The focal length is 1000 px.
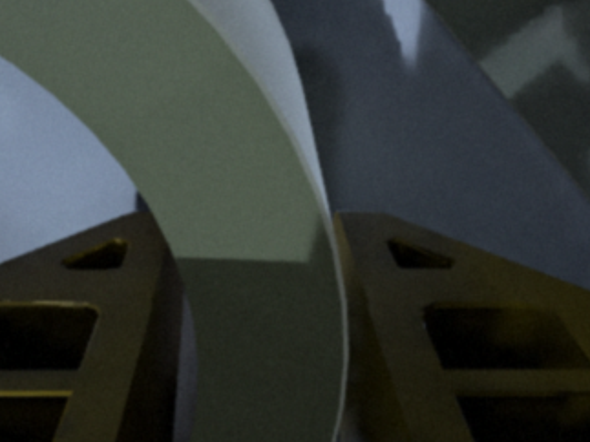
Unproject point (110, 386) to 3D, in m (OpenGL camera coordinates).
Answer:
(-0.013, -0.012, -0.071)

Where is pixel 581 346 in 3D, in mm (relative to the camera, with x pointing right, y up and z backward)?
(22, -9, -78)

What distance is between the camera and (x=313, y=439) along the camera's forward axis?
10.0 cm

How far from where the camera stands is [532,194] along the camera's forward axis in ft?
0.47

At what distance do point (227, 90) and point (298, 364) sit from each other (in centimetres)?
2.8

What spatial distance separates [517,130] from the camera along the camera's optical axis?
13.9cm

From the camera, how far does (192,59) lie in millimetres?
82

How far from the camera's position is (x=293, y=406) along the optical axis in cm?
9.8

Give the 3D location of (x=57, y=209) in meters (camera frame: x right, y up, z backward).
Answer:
(-0.034, 0.002, -0.141)

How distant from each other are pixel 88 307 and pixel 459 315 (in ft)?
0.10

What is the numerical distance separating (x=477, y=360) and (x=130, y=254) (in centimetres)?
3.2

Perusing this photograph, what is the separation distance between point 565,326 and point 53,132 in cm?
8.0

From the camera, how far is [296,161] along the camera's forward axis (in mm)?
87

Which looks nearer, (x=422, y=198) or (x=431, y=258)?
(x=431, y=258)

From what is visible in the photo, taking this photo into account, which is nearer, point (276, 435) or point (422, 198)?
point (276, 435)

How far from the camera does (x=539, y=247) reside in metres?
0.15

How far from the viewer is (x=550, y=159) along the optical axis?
141mm

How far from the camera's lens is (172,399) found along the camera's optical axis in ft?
0.34
